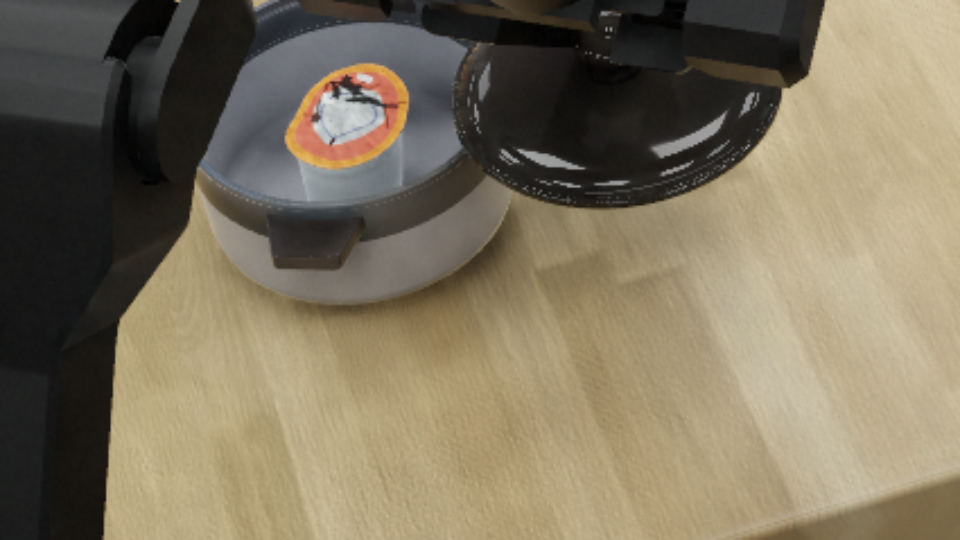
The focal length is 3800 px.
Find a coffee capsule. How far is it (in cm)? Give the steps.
Position in the image: (367, 125)
Endpoints: (286, 132), (402, 132)
Size in pixels = 402 - 286 = 116 px
Actual size ~ 4.4 cm
Distance from the camera = focal length * actual size / size in pixels = 3800 * 4.4 / 116 = 144.1 cm
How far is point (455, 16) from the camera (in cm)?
131.7
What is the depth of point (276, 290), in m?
1.416
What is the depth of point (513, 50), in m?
1.387
